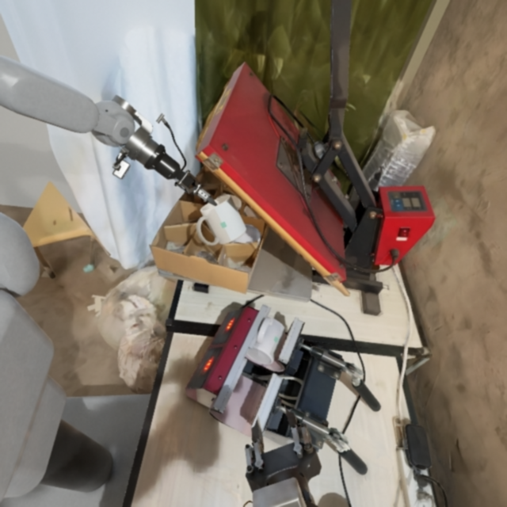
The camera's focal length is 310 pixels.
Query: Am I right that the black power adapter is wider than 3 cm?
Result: Yes
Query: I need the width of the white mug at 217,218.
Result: 11.7 cm
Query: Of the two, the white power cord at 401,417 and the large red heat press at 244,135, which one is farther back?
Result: The white power cord
